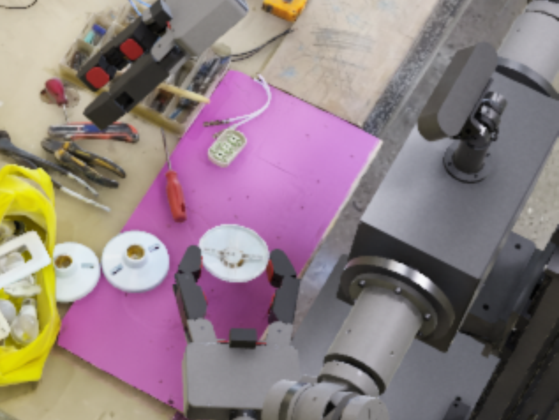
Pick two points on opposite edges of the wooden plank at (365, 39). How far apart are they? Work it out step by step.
Actual size ≈ 20.4 cm
Edge pixels: (307, 4), (401, 62)
Apparent size = √((401 − 307)² + (62 − 4)²) = 110 px
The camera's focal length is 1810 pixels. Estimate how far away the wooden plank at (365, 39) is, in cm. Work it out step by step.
Depth = focal length × actual size / apparent size = 1810 × 20.4 / 110 = 335.7 cm
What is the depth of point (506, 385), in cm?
280.8
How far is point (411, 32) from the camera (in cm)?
327.1
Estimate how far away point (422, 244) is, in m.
2.450
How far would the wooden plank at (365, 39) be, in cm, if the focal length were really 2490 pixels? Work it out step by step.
Depth = focal length × actual size / apparent size = 2490 × 20.4 / 110 = 461.8 cm
